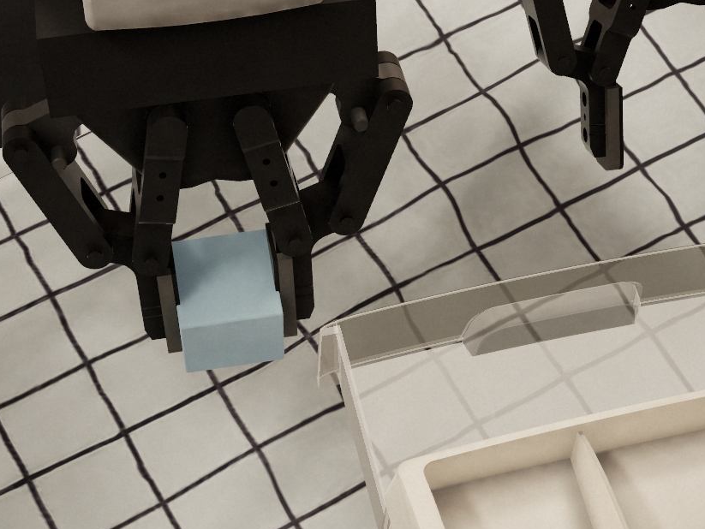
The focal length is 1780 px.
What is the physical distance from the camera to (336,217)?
59.9cm

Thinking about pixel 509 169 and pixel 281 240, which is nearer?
pixel 281 240

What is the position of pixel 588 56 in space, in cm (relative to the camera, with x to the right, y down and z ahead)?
(9.9, -8.7, 74.9)

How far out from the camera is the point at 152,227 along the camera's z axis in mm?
589

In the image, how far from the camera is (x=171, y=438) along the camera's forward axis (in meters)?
0.805

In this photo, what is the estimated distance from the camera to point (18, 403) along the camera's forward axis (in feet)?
2.651

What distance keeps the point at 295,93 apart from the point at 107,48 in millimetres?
108

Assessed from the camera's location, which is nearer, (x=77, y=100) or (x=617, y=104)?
(x=77, y=100)

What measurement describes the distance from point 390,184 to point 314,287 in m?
0.069

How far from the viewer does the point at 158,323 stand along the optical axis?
2.037ft

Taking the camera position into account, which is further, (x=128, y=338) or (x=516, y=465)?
(x=128, y=338)

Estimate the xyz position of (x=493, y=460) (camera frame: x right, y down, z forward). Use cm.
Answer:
(4.7, 6.5, 59.1)

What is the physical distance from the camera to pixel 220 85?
0.482m

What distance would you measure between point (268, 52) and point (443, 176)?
1.312ft

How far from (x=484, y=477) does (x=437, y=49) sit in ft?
1.190

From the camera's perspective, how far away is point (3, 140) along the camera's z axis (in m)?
0.563

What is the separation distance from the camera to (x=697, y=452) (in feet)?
2.003

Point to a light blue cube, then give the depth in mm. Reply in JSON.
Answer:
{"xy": [230, 334], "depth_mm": 618}
